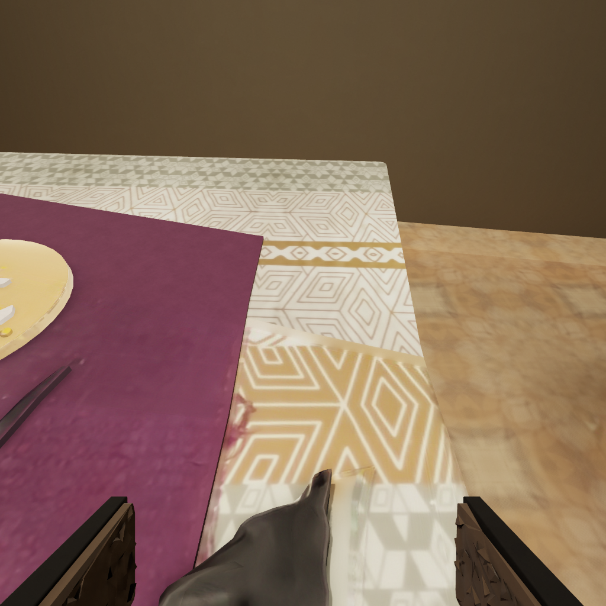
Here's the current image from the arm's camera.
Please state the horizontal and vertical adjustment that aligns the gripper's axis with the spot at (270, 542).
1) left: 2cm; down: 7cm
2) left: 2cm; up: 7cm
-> 1
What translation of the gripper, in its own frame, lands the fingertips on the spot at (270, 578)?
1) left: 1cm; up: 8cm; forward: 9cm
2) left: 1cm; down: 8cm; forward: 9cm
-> 2
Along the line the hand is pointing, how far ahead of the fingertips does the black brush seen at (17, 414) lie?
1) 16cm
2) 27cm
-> 1
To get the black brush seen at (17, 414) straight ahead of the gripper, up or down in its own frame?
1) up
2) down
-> 2
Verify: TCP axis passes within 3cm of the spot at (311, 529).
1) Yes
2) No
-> 2
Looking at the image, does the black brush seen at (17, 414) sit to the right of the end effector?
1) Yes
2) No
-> 2
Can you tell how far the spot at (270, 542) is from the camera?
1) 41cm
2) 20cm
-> 2
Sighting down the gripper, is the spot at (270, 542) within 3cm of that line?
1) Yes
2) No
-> 2
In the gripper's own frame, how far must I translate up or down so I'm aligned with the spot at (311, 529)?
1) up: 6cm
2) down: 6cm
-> 2
